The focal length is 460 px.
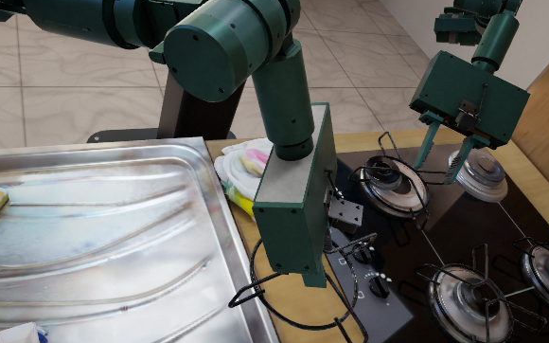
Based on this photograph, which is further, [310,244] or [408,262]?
[408,262]

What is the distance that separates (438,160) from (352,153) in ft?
0.681

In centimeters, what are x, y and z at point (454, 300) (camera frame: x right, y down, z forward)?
(28.0, 20.0, 71.3)

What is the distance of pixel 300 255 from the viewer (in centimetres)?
40.0

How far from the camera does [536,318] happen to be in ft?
2.503

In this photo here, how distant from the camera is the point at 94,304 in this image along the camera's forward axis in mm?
556

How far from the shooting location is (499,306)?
0.708 m

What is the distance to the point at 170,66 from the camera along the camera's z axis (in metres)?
0.294

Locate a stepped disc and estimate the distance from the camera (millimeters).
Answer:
[476, 162], 945 millimeters

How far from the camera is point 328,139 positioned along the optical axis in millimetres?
466

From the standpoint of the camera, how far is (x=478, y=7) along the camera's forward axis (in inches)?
29.07

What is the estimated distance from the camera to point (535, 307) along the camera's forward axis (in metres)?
0.779

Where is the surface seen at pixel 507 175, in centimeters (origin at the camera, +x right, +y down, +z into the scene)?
(51.4, 0.9, 101.3)

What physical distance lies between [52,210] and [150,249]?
5.56 inches

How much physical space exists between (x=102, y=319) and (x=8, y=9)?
1.163 feet

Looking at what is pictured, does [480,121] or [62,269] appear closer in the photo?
[62,269]

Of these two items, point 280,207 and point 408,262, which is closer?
point 280,207

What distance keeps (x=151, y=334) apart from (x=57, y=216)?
0.209m
